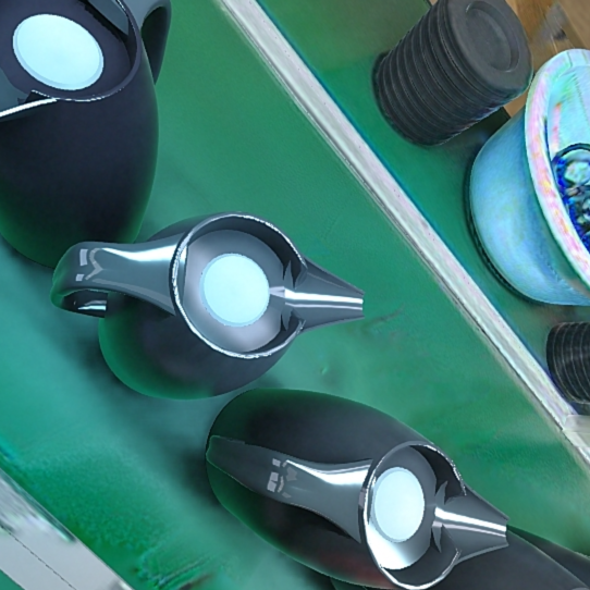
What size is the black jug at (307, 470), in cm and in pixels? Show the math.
True size ~ 20.5 cm
Edges: (214, 423), (477, 555)
Apparent size = sqrt((477 - 214)**2 + (555 - 423)**2) = 294 px
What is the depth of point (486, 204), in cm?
53.1
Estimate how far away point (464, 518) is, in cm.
23.0
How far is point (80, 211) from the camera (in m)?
0.234
